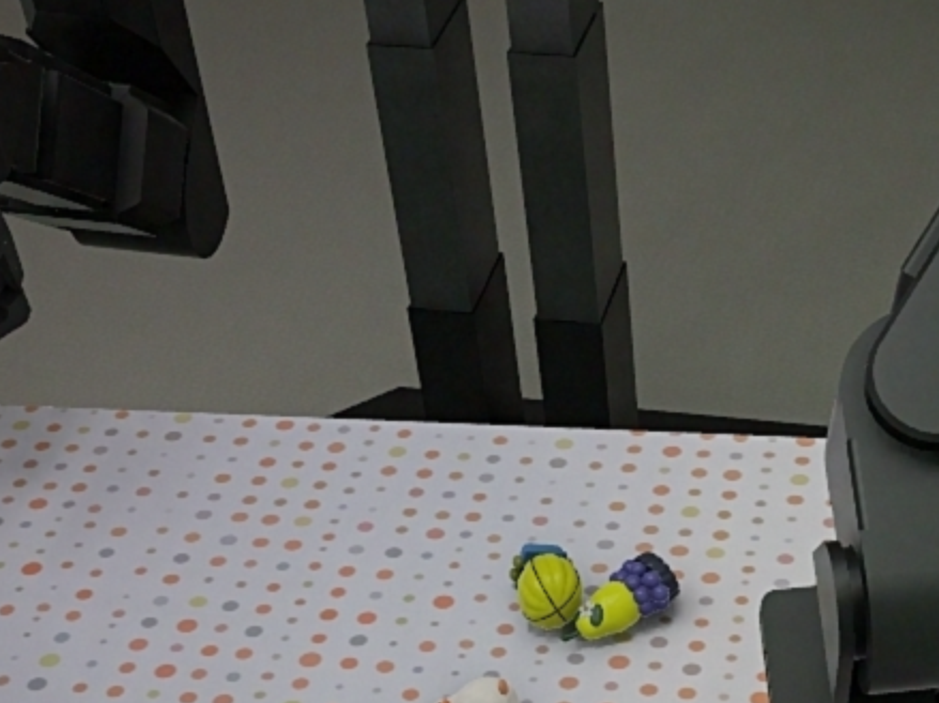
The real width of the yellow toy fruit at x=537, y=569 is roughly 0.03 meters.
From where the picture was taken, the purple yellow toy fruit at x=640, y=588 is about 0.87 meters away.
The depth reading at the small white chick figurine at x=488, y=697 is 0.82 meters.
